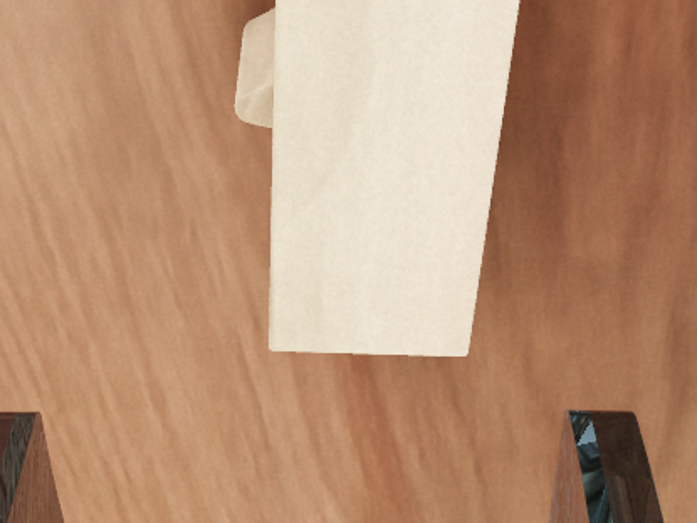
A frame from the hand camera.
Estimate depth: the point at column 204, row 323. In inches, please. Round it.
9
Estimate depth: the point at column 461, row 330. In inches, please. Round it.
7
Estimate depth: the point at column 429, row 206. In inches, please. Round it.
6
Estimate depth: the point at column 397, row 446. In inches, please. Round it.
10
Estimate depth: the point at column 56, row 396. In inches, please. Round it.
9
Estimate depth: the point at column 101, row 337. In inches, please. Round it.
9
